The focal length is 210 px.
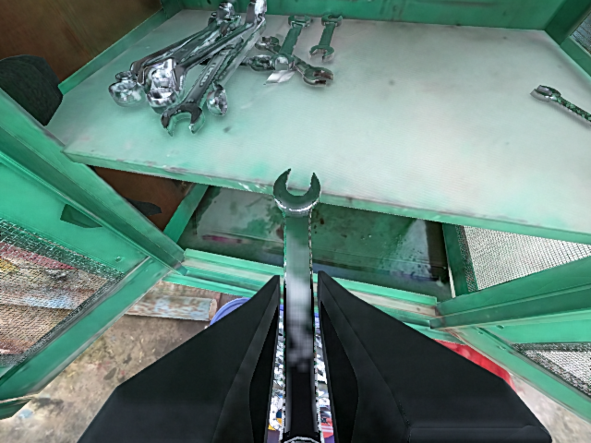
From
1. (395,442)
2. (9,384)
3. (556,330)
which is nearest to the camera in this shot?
(395,442)

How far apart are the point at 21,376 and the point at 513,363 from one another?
67.2cm

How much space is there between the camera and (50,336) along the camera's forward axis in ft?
0.960

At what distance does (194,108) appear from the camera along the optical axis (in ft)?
0.697

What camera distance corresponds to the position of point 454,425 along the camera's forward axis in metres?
0.027

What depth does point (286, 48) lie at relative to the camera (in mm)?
276

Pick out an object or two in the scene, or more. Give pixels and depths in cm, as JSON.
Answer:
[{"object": "wrench", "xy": [295, 398], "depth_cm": 8.8}]

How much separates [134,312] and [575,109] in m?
0.778

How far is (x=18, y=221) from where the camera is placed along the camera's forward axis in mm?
204

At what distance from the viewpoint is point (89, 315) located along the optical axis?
31.7cm

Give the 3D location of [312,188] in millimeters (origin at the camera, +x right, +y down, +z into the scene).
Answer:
(10, -20, 132)

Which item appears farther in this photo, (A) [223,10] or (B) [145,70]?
(A) [223,10]

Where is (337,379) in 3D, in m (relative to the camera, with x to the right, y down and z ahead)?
(0.015, 0.055, 0.075)

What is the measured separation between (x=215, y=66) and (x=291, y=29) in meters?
0.145

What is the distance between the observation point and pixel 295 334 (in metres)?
0.098

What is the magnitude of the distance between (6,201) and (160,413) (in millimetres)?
290

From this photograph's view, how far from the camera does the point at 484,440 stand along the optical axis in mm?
28

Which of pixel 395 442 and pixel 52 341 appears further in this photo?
pixel 52 341
